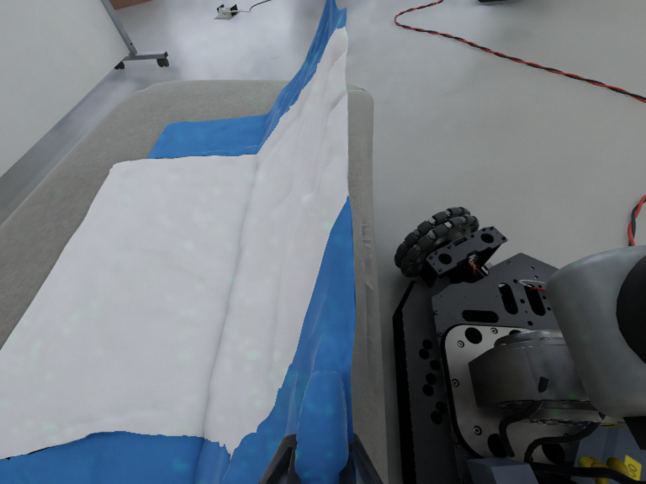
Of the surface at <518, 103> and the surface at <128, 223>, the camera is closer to the surface at <128, 223>.
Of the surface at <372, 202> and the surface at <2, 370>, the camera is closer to the surface at <2, 370>.
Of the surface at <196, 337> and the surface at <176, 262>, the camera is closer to the surface at <196, 337>.
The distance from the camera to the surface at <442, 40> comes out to 140.9 centimetres.
